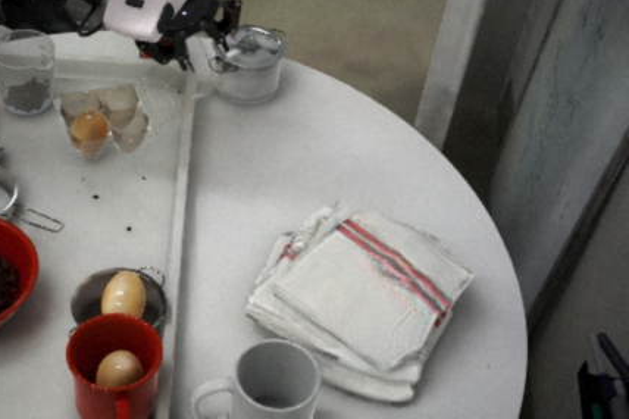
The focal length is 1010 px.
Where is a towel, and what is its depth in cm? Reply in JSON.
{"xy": [347, 263], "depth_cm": 106.3}
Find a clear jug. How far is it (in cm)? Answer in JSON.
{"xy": [19, 84], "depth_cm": 126.3}
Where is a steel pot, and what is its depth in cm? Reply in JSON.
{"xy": [262, 84], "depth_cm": 135.3}
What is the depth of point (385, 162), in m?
1.31
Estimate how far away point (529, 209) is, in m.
1.93
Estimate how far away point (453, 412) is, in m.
1.04
